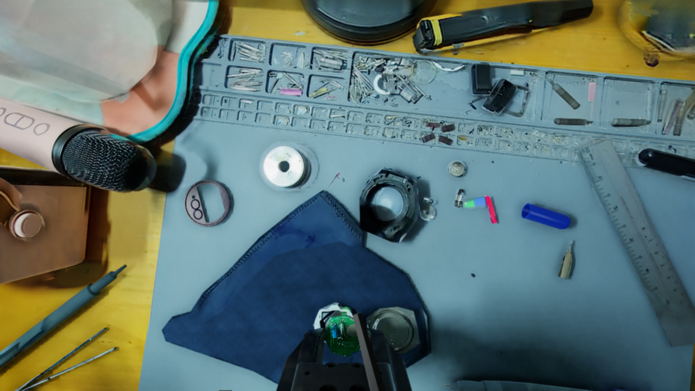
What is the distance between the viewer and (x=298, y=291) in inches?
8.87

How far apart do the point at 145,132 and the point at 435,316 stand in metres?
0.239

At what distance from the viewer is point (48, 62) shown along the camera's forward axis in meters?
0.175

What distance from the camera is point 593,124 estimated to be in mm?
222

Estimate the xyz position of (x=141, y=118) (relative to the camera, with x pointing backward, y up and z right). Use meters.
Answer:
(-0.228, 0.055, -0.148)

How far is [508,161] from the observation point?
22.7 centimetres

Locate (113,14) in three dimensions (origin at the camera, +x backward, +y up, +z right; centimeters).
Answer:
(-18.2, 10.4, -13.4)

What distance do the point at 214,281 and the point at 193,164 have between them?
87 millimetres

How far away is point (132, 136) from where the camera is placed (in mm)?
218

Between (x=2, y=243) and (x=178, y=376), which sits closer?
(x=2, y=243)

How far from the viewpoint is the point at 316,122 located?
23.2 cm

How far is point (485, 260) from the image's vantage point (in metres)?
0.226

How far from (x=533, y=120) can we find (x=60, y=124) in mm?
304

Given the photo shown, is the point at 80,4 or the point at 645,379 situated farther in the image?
the point at 645,379

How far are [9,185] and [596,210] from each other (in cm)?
36.0

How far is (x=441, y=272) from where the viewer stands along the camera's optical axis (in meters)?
0.227

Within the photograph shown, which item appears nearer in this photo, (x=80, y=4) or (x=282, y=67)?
(x=80, y=4)
